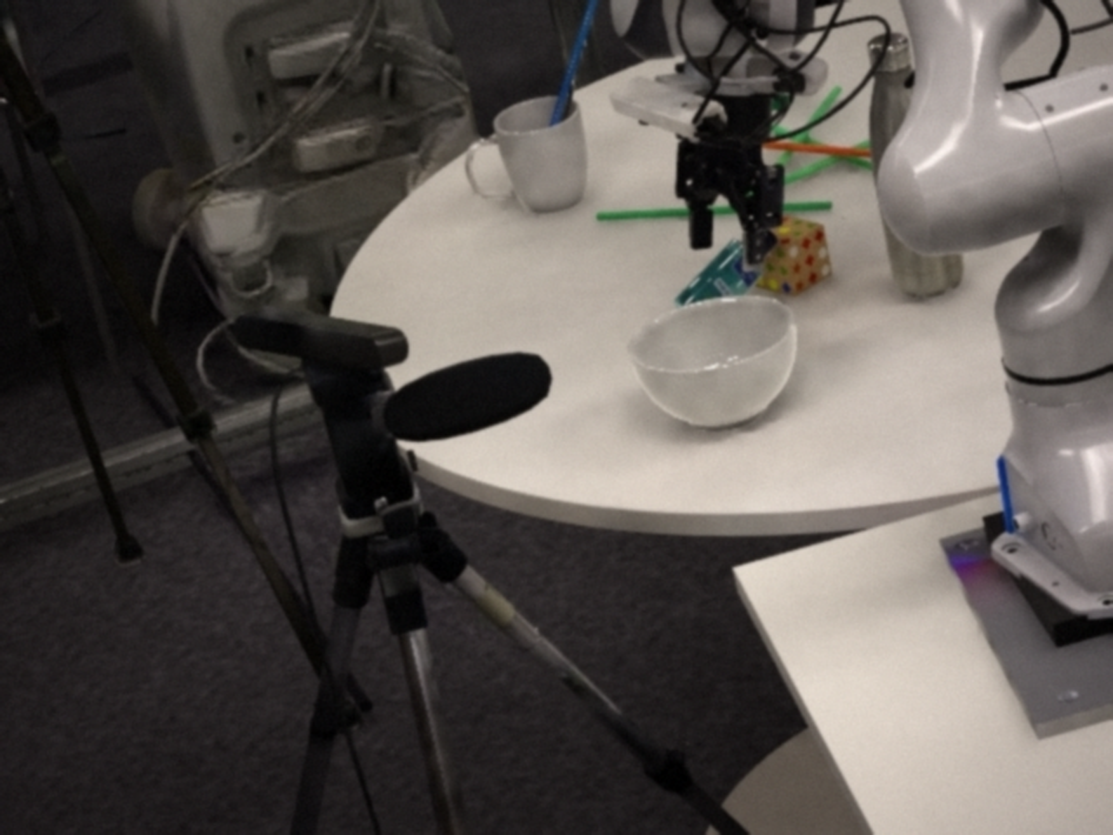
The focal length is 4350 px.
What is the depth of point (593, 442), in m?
3.957
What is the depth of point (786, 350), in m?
3.884
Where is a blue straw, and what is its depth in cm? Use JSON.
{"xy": [576, 58], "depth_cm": 444.4}
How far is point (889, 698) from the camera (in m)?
3.448
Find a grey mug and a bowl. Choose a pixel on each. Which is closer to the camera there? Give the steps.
Grey mug: at (546, 153), depth ≈ 440.3 cm
Bowl: at (727, 354), depth ≈ 399.3 cm
Compare the depths: 399.3 < 440.3
Closer: bowl
